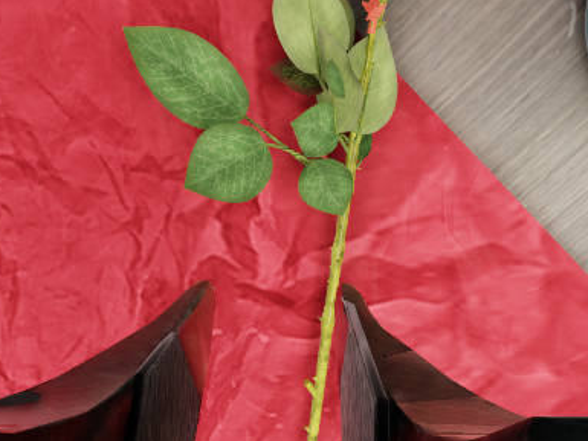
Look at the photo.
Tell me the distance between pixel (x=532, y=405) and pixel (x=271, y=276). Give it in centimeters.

approximately 13.3 cm

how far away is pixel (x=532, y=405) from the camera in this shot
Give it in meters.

approximately 0.254 m

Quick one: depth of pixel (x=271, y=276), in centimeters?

approximately 25.4 cm

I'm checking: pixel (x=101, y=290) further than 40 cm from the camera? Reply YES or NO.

NO

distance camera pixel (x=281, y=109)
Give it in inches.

approximately 9.4 in

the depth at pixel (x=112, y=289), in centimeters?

approximately 26.0 cm

